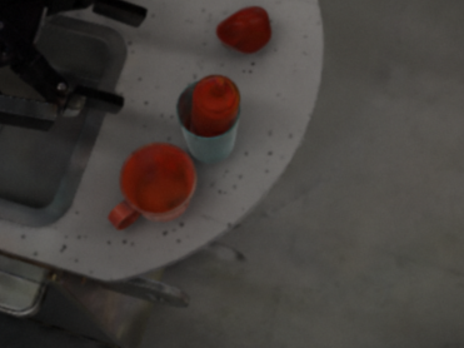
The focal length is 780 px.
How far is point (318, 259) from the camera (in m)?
1.160
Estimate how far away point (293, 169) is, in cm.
122.0
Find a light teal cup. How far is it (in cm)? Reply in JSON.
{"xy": [204, 147], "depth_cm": 59.3}
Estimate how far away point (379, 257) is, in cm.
115.9
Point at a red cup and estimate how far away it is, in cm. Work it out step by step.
Location: (154, 190)
Edges: (147, 218), (167, 143)
Span in pixels = √((167 - 147)² + (218 - 143)²) = 78 px
Real span ≈ 6.0 cm
Distance from the camera = focal length × real span / span in pixels = 780 × 6.0 / 78 = 60.0 cm
